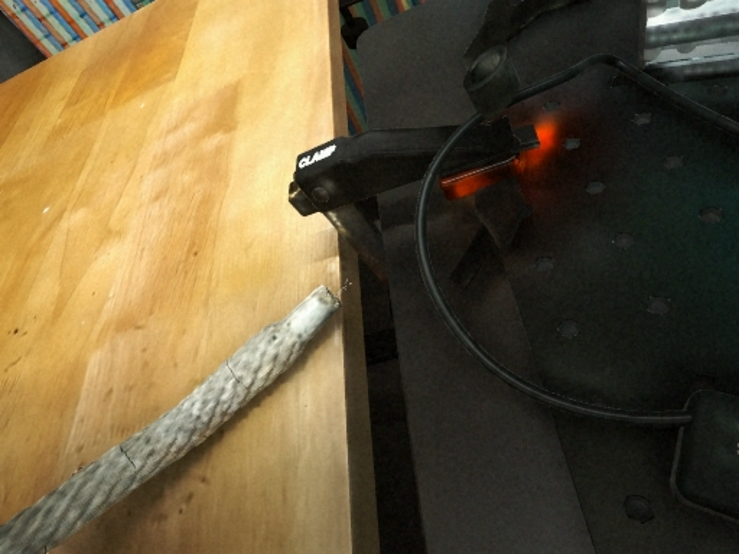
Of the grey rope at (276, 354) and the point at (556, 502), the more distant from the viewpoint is the grey rope at (276, 354).
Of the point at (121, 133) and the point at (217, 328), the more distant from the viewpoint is the point at (121, 133).
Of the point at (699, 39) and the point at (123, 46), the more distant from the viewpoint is the point at (123, 46).
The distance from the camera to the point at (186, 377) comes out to 222mm.
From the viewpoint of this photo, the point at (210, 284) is 252mm away.
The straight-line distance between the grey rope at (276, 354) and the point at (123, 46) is 496mm.
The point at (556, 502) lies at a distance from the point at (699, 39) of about 161mm.
